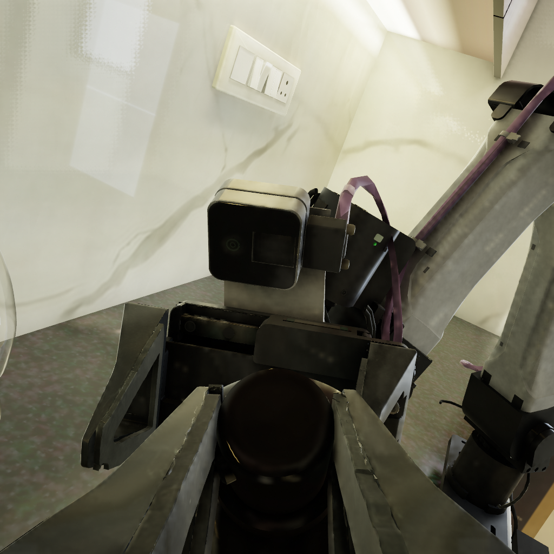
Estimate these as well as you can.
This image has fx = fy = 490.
Question: how far apart the cabinet door @ (505, 38) and the spot at (449, 450)
A rough figure will do.
Answer: 0.73m

Question: As seen in the photo, which lies farther from the camera: the cabinet door @ (505, 38) or the wall switch plate @ (259, 67)?
Answer: the cabinet door

Question: How far into the scene is the spot at (417, 486), counting from the camera? A rough figure will do.
Answer: 0.06m

Question: From the viewpoint of this shot, is the spot at (236, 441) under 0.05m away? Return a boolean.
Answer: false

Question: Depth reading at the spot at (303, 542)? A rough figure will do.
Answer: 0.10m

